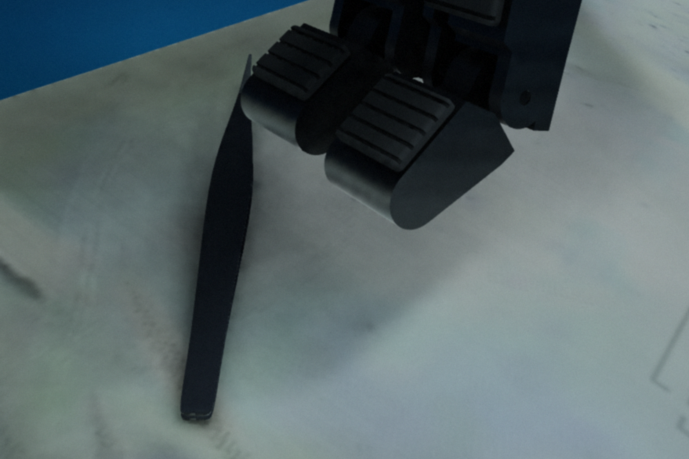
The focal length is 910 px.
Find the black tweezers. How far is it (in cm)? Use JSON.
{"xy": [212, 298], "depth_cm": 18.8}
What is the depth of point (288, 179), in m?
0.24
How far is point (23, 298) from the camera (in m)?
0.18
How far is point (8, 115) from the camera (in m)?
0.22
